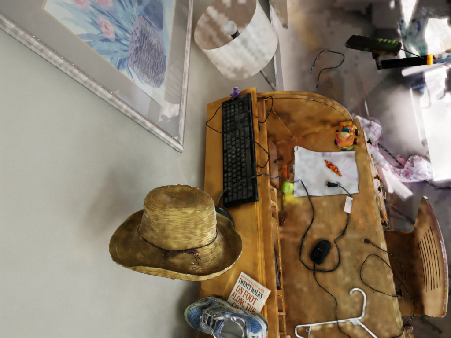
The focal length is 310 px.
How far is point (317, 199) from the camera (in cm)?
138.9
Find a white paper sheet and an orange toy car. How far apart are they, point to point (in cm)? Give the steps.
White paper sheet: at (312, 180), depth ≈ 143.3 cm
Orange toy car: at (347, 143), depth ≈ 136.2 cm
Difference in the image plane ≈ 21.1 cm
Depth difference = 143.3 - 136.2 = 7.1 cm
Straight-line distance = √(difference in the image plane² + depth difference²) = √(21.1² + 7.1²) = 22.3 cm
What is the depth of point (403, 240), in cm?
146.6
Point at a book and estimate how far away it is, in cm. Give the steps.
Position in the image: (254, 292)
Edges: (233, 287), (265, 302)
Size in pixels = √((265 - 233)² + (302 - 287)²) = 35 px
True size ≈ 10.8 cm
Depth = focal length · true size / size in pixels = 310 · 10.8 / 35 = 95.7 cm
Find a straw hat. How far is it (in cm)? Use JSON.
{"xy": [146, 240], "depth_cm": 69.8}
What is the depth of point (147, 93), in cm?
107.2
